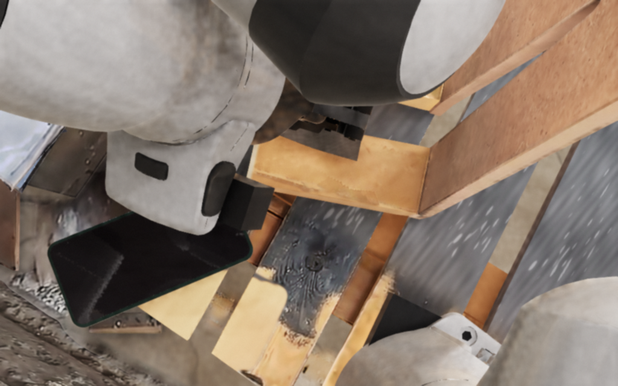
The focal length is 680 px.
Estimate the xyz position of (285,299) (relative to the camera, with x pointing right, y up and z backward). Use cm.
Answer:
(-2.1, -9.6, -61.7)

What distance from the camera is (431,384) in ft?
1.435

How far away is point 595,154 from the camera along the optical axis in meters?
0.650

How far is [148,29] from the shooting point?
24.9 centimetres

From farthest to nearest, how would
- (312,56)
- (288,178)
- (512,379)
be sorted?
(288,178), (512,379), (312,56)

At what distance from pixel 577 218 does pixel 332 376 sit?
273 mm

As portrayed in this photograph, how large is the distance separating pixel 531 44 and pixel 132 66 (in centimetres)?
23.6

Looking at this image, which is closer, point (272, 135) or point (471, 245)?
point (272, 135)

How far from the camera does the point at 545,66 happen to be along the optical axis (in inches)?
13.68

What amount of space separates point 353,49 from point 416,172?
1.314 feet

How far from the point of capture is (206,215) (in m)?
0.354

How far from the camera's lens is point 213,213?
36.0 cm

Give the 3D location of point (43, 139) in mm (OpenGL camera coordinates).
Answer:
(-313, 64, -805)

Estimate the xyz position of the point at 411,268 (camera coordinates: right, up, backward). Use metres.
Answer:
(0.095, -0.070, -0.631)

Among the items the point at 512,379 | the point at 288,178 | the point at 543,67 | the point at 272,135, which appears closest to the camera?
the point at 512,379

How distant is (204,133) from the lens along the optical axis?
1.083ft

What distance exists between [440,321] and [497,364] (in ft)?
1.050

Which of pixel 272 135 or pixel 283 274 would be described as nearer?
pixel 272 135

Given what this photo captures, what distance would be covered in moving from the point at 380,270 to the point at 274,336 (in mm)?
118

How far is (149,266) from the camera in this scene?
1.985 feet

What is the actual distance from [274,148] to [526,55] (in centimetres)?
24.7

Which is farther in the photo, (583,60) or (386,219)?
(386,219)

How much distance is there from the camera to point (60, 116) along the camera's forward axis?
25.5 centimetres
